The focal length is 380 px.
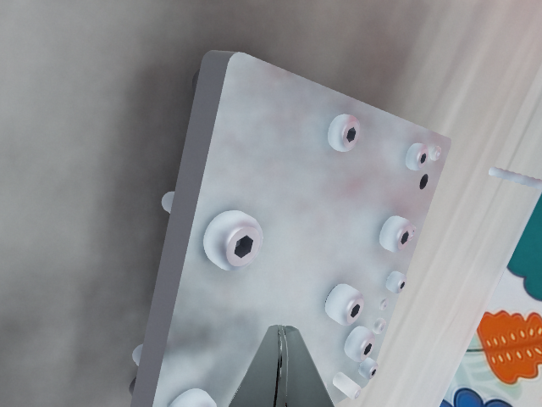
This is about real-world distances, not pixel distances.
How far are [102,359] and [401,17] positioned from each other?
178 millimetres

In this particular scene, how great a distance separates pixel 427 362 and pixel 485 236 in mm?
135

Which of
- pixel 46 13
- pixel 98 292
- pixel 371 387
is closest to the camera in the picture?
pixel 46 13

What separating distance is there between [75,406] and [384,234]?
11.3 cm

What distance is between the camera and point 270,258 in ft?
0.32

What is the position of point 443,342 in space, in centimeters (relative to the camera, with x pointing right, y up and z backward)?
(17.6, -14.1, -38.6)

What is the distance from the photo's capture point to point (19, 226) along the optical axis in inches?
3.61

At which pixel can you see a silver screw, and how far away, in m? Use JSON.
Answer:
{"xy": [341, 297], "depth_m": 0.119}

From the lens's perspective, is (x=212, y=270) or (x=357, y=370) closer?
(x=212, y=270)

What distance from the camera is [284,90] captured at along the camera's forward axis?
0.271ft

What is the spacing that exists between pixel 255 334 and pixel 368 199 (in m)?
0.05

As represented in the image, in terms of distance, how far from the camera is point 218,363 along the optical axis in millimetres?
96

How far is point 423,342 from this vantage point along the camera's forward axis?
0.34 m

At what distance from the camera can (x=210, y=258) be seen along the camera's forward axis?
7.9 centimetres

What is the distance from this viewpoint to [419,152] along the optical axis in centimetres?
12.5

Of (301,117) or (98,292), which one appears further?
(98,292)

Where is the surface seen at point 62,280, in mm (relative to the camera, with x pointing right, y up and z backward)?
(-56, -21, -103)

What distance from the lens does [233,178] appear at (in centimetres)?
8.1
